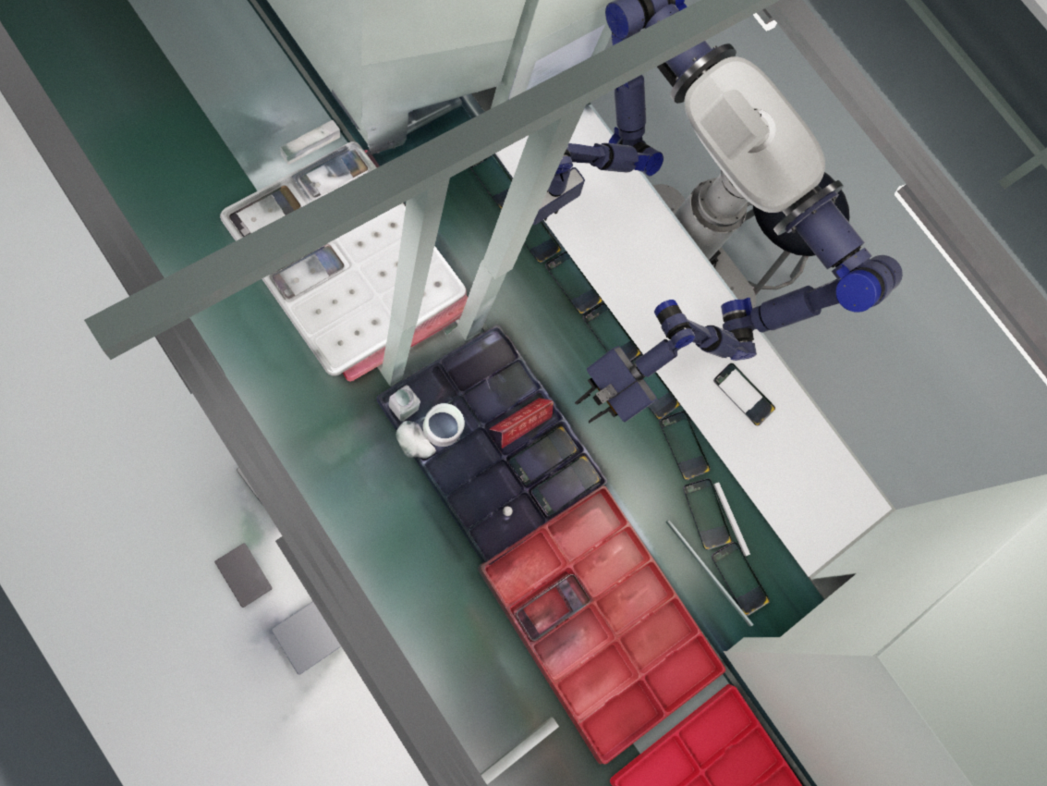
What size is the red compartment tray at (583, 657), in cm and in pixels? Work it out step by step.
Real size ~ 52.0 cm
Edges: (539, 526), (664, 719)
Apparent size = sqrt((664 - 539)**2 + (719 - 526)**2) = 230 px
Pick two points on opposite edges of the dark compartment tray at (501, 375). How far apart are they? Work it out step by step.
Real size ~ 47.8 cm
Edges: (438, 358), (545, 522)
Apparent size = sqrt((545 - 438)**2 + (522 - 358)**2) = 196 px
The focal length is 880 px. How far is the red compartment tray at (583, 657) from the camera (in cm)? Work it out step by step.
Distance from the camera = focal length * real size / apparent size = 880 * 52.0 / 230 = 199.0 cm
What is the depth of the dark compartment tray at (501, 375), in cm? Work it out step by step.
Distance from the camera = focal length * real size / apparent size = 880 * 47.8 / 196 = 214.6 cm
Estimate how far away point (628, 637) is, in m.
2.078
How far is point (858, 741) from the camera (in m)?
1.734
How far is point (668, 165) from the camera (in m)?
3.370
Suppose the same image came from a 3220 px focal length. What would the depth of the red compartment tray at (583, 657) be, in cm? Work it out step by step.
Distance from the camera = focal length * real size / apparent size = 3220 * 52.0 / 230 = 728.0 cm
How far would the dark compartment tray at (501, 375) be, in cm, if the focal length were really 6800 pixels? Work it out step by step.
Distance from the camera = focal length * real size / apparent size = 6800 * 47.8 / 196 = 1658.4 cm
